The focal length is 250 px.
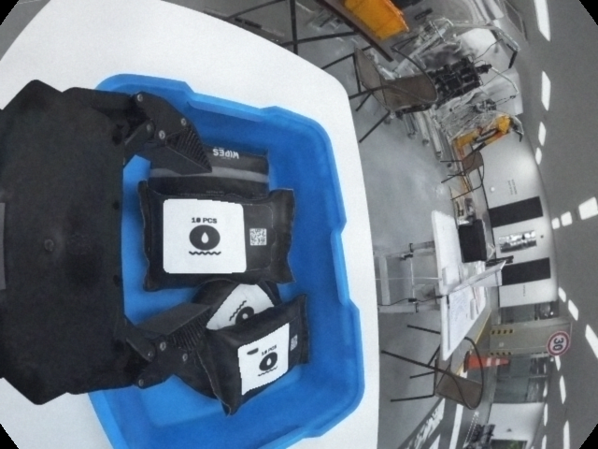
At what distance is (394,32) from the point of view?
830 mm

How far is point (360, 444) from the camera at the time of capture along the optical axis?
0.305 m

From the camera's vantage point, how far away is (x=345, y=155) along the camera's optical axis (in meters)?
0.414

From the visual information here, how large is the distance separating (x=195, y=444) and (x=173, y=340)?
0.429 ft

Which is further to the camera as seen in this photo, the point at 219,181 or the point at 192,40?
the point at 192,40

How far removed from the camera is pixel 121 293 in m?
0.064

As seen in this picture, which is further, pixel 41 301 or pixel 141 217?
pixel 141 217

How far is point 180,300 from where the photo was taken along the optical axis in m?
0.200

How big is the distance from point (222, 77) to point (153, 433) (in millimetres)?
406

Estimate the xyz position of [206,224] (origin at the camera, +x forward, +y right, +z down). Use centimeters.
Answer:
(17.8, -7.0, 0.0)

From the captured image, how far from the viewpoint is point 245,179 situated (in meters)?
0.223

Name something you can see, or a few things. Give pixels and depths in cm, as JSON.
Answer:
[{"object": "black packet", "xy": [256, 244], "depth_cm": 19.9}, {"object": "chair", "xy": [458, 385], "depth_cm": 111.9}, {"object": "black box", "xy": [468, 233], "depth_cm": 100.1}, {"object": "orange bin", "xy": [381, 18], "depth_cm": 76.0}]

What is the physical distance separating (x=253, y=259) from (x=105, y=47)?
30.6cm

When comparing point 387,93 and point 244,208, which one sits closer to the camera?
point 244,208

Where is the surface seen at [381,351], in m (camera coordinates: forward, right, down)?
(1.607, 0.616, 0.943)

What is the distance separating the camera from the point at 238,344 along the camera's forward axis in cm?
16.7

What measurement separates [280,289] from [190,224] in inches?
5.46

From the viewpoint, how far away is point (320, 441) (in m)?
0.259
